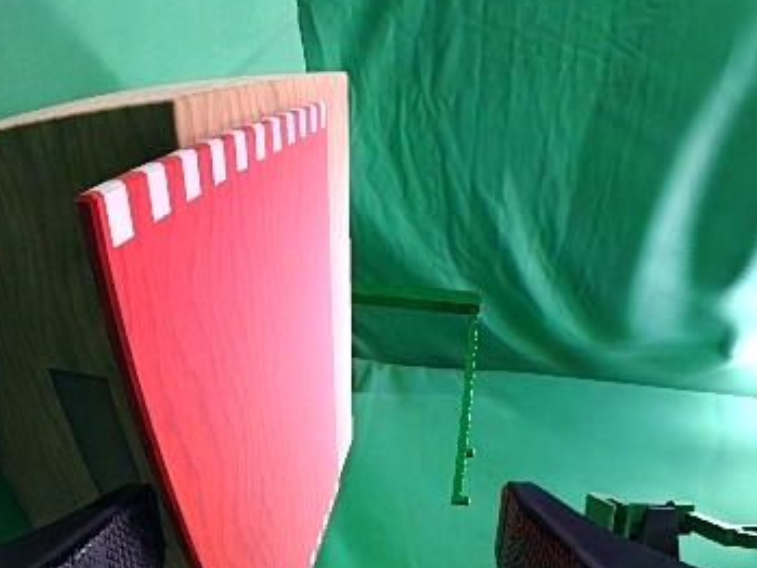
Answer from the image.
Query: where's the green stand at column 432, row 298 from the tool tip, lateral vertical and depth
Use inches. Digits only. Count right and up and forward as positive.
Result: [+2.8, +0.2, +12.5]
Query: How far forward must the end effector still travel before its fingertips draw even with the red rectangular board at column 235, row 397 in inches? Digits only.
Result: 0.5
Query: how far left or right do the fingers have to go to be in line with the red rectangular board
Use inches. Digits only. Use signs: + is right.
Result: -0.8
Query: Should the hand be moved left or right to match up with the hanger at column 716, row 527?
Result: right
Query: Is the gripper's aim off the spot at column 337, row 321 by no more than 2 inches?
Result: Yes
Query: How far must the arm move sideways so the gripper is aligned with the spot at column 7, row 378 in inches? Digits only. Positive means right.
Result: -3.9
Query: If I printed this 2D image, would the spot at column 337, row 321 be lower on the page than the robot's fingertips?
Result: No
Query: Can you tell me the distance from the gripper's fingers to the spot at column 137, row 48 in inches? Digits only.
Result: 9.5
